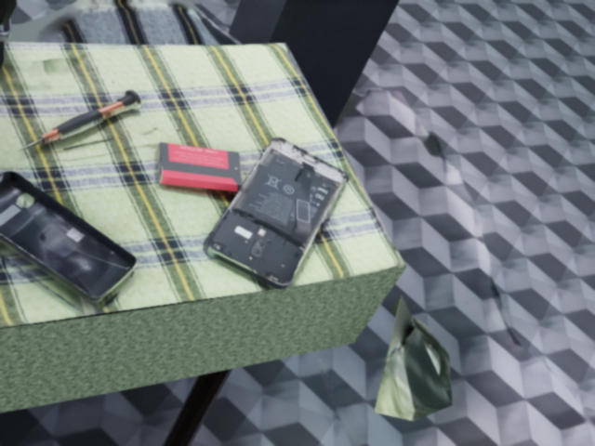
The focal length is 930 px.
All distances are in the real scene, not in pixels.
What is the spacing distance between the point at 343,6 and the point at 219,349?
1.715ft

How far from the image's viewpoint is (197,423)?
1005 millimetres

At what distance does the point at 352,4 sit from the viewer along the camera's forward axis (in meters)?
1.140

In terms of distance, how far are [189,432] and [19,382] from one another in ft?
1.128

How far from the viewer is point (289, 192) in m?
0.815

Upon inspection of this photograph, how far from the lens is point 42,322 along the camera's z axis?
2.166ft

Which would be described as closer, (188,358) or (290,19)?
(188,358)

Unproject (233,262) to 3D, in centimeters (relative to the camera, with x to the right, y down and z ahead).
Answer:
(-5.1, 3.1, 74.3)

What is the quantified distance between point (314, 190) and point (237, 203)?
79 millimetres

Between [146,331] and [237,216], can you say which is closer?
[146,331]

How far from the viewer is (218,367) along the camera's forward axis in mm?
820

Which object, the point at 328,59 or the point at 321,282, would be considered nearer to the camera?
the point at 321,282

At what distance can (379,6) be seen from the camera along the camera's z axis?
1.152m

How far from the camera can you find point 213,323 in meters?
0.754

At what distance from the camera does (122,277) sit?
2.257 feet

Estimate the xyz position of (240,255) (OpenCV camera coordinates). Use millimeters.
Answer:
(-46, 26, 750)

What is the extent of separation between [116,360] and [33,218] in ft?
0.425
